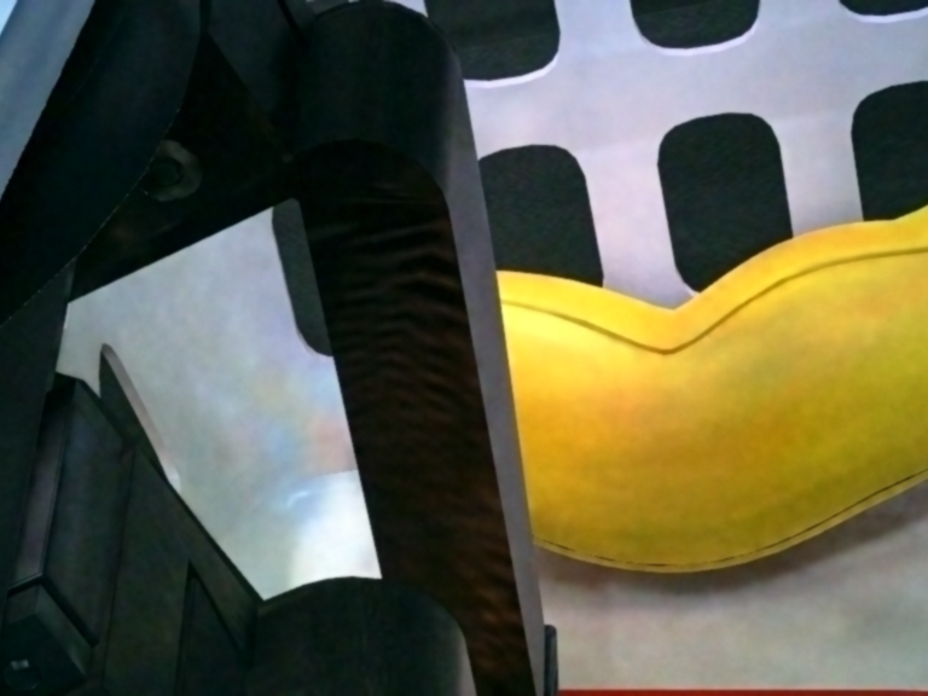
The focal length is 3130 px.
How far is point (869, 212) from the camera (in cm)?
45.4
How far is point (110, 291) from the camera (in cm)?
38.8
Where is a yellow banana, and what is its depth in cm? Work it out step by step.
Location: (902, 344)
Edge pixels: (779, 243), (860, 512)
Span in pixels = sqrt((860 - 779)^2 + (512 - 243)^2) = 281 px
True span ≈ 3.4 cm
Distance = focal length * true span / span in pixels = 3130 * 3.4 / 281 = 37.9 cm
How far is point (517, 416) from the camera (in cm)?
37.8
